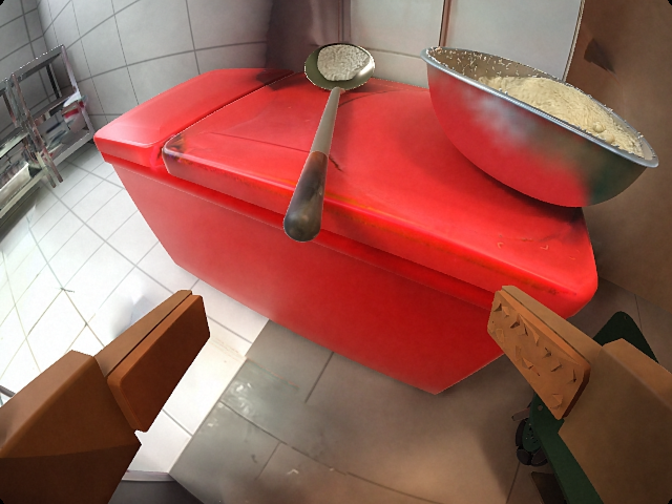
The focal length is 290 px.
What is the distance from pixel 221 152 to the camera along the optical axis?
1.181 ft

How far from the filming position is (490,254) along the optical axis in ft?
0.790

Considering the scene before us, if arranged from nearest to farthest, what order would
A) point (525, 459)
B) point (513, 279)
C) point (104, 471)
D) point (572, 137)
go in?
point (104, 471)
point (572, 137)
point (513, 279)
point (525, 459)

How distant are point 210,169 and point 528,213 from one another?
39.9 cm

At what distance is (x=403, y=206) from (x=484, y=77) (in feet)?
1.154

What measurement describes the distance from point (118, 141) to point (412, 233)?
23.13 inches

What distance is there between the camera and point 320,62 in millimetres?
530

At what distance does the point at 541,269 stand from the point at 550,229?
70mm

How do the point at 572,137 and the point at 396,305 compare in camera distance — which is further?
the point at 396,305

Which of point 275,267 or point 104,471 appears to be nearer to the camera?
point 104,471

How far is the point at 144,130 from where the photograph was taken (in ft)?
1.480

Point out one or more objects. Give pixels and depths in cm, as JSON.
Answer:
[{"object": "long ladle", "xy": [333, 59], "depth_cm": 53.3}, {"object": "large steel bowl", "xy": [487, 116], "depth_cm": 22.5}]

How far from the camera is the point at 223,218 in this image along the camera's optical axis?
1.508ft

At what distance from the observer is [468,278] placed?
267 millimetres

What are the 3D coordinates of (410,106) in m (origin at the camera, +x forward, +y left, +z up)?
(0.464, -0.134, 0.264)

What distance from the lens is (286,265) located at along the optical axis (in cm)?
47.0

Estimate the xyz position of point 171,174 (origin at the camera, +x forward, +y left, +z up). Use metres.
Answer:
(0.407, 0.270, 0.127)

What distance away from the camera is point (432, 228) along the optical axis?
0.261 metres
